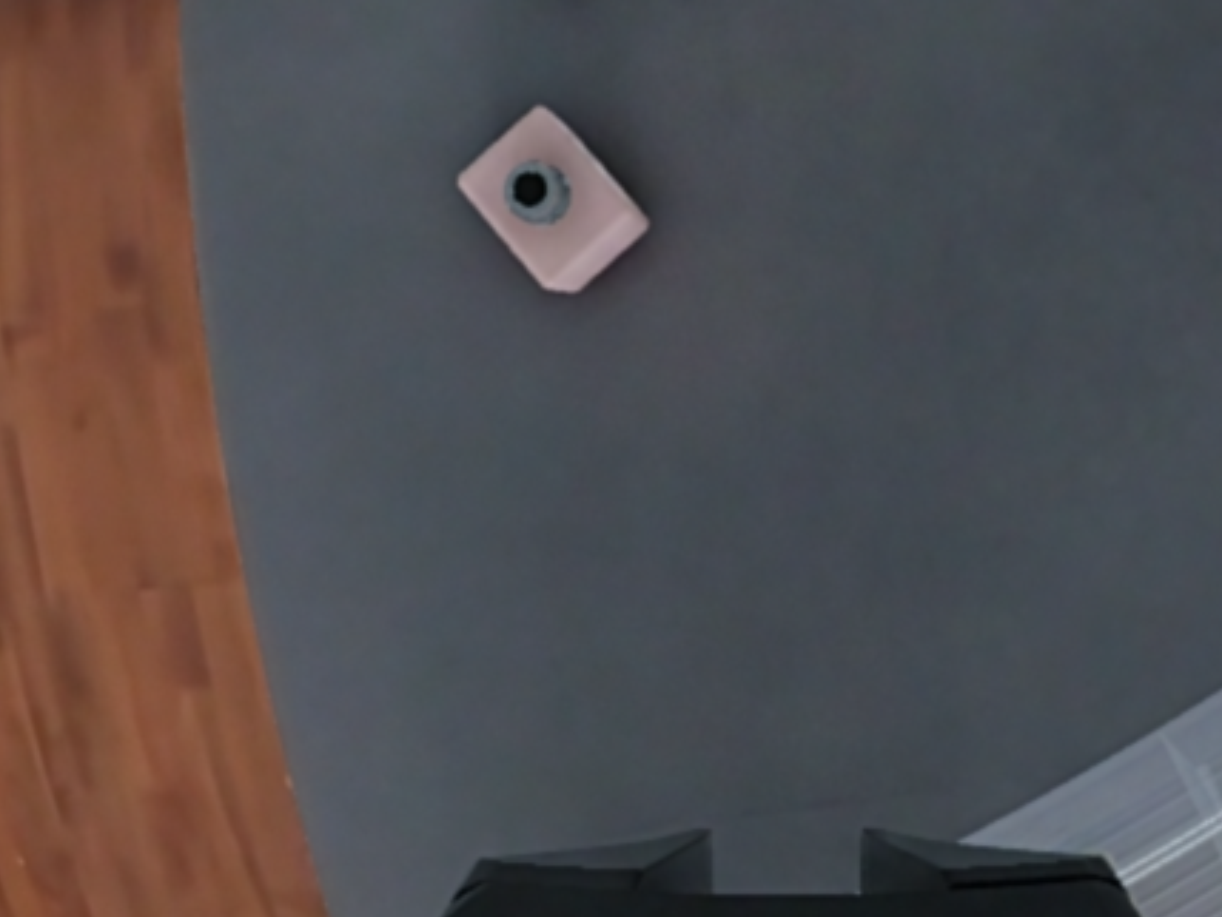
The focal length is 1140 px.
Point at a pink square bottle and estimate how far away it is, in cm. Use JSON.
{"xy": [528, 172], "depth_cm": 22.4}
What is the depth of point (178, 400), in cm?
100.2
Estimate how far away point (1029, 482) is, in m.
0.265
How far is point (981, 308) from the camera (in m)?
0.266
